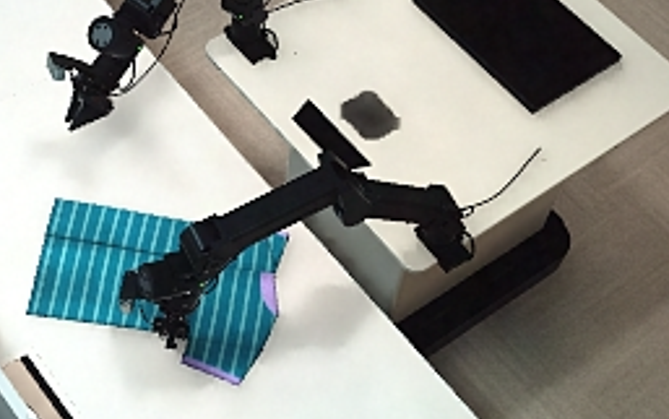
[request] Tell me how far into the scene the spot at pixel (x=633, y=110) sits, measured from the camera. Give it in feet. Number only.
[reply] 8.1
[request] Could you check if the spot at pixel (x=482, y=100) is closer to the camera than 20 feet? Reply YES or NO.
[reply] YES
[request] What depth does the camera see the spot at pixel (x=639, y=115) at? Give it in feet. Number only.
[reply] 8.0
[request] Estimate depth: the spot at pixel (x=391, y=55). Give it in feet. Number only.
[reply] 8.1
